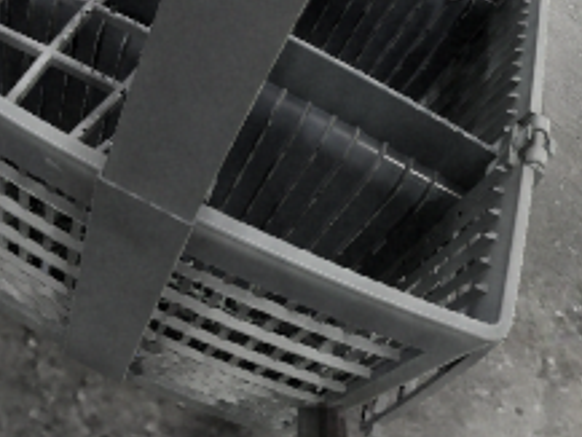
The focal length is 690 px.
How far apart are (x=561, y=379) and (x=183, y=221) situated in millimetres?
229

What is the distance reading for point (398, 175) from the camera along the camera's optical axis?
0.590 ft

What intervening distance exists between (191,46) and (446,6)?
17.8 centimetres

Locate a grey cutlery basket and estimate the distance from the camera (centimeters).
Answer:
[285,30], 8.6 centimeters

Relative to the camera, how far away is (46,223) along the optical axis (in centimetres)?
15.2

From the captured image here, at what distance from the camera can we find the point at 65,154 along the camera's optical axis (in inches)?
4.57

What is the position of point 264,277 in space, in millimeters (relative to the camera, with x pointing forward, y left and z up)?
(129, 5, -11)

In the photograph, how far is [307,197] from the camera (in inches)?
7.73

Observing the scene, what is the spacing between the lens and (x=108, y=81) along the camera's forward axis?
0.431 ft

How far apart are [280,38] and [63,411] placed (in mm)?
163

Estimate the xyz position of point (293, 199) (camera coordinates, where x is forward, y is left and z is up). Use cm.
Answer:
(19.9, -0.1, 0.5)

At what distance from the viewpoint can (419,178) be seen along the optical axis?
180 mm

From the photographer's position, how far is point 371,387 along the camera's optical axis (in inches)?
6.45

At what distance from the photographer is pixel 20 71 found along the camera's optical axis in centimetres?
19.3
